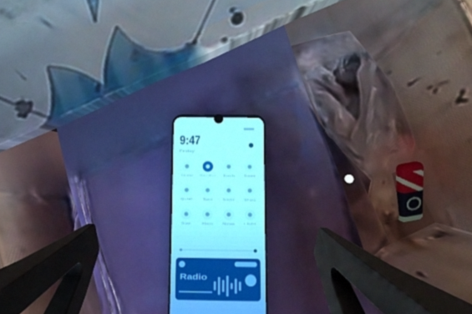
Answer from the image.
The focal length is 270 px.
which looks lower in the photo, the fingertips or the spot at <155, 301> The spot at <155, 301> is lower in the photo.
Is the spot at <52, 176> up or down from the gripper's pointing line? For pointing at the spot at <52, 176>, the required vertical shift in the gripper frame is down.
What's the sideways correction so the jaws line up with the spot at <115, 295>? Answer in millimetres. Estimate: 67 millimetres left.
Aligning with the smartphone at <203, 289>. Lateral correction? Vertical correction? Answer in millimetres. Move 3 millimetres left and 94 millimetres down to align with the smartphone.
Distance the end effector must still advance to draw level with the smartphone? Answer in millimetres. The smartphone is 52 millimetres ahead.
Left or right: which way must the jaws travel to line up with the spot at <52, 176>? Easy: left.
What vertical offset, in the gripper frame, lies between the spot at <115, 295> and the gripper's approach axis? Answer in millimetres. Go 101 millimetres down.
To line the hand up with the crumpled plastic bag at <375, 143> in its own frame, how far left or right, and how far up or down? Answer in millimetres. The in-plane displacement from the gripper axis to the crumpled plastic bag at <375, 143> amounts to 152 millimetres right and 18 millimetres down.
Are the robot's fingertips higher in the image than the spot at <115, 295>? Yes.
